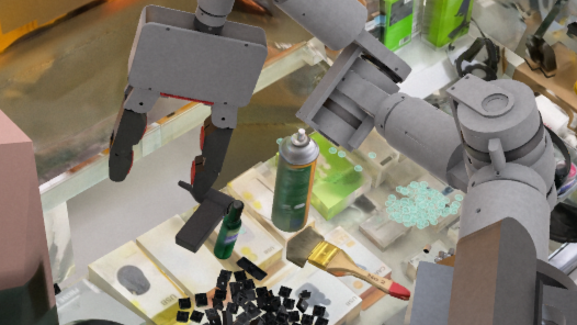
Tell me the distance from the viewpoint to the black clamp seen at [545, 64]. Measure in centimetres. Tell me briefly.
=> Its depth is about 188 cm.
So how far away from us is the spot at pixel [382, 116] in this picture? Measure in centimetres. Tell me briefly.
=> Somewhere near 137 cm.
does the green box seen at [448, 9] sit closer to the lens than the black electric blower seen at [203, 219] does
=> No.
